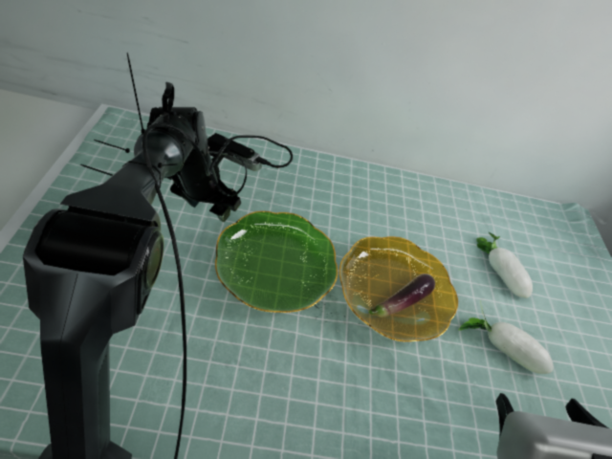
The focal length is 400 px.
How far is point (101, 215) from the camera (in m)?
0.380
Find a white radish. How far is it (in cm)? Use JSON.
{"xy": [533, 361], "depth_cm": 76.5}
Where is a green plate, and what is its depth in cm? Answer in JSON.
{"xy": [259, 274], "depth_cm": 81.6}
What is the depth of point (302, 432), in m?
0.647
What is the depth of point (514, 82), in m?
0.920
